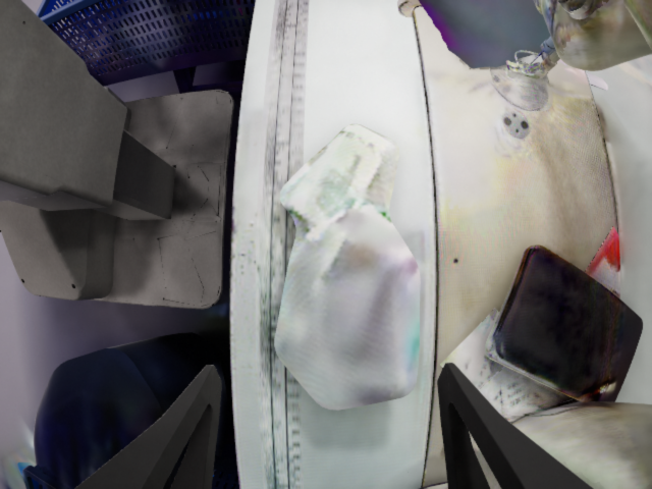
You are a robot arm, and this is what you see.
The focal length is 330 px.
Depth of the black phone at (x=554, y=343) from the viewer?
0.176 metres.

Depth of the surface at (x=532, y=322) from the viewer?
0.178 metres.

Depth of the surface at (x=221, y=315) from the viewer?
0.873 metres.

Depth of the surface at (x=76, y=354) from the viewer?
0.849 metres.

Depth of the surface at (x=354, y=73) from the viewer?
0.203 metres.

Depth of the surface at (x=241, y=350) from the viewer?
0.186 metres.

